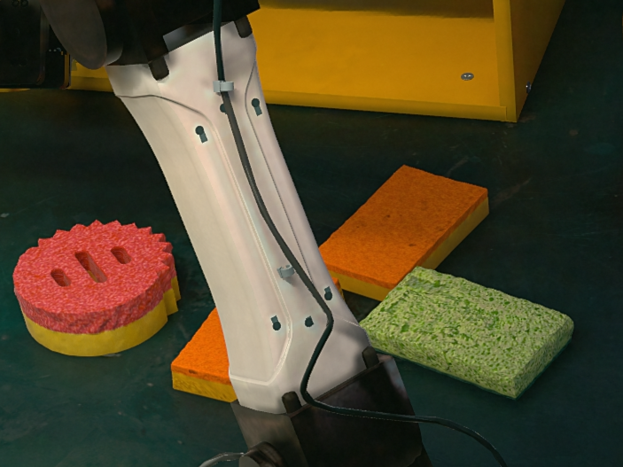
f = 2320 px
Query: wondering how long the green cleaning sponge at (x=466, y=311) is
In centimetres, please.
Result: approx. 12 centimetres
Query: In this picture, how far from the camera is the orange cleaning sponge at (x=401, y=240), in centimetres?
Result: approx. 152 centimetres
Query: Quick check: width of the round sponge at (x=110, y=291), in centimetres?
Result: approx. 10 centimetres
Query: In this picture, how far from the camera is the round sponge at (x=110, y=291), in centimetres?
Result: approx. 149 centimetres
